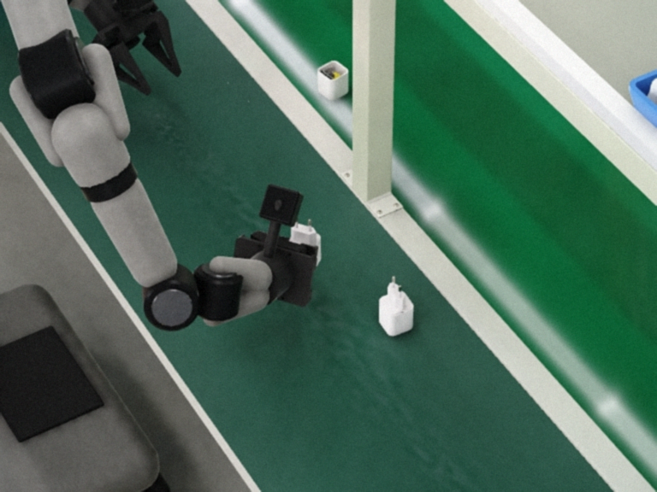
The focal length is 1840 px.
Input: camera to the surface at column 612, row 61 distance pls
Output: Approx. 1.99 m
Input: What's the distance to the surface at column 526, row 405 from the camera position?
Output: Approx. 2.23 m
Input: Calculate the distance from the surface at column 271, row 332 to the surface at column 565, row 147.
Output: Approx. 0.53 m
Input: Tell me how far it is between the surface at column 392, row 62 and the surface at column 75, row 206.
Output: Approx. 0.48 m
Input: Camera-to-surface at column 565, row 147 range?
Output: Approx. 2.57 m
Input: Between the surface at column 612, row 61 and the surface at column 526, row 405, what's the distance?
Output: Approx. 0.47 m
